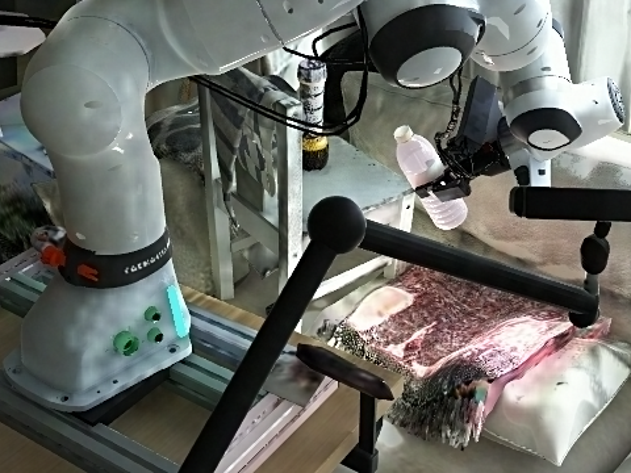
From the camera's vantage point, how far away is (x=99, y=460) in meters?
0.94

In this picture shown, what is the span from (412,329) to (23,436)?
754mm

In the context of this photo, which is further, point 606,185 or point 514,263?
point 514,263

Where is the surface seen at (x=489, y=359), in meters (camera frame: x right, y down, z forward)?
(0.266, 0.188, 1.390)

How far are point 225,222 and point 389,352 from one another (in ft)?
1.35

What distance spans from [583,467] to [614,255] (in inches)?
14.19

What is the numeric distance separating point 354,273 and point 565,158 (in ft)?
1.42

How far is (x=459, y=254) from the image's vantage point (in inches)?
32.73

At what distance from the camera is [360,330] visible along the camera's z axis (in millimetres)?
1584

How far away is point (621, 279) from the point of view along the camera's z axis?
1567 mm

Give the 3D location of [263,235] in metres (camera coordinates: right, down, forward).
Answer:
(-0.090, -0.001, 1.586)

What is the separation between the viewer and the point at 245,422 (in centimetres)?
98.0

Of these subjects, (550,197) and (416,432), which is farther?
(416,432)

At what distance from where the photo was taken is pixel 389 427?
4.865 feet

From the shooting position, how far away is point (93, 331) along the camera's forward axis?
992 millimetres

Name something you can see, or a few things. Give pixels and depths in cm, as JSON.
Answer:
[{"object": "plastic bottle", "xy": [418, 170], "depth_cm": 144.8}, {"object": "pillow", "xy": [576, 393], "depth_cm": 137.9}]

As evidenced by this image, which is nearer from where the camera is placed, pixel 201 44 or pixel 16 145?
pixel 201 44

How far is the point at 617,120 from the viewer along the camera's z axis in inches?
49.54
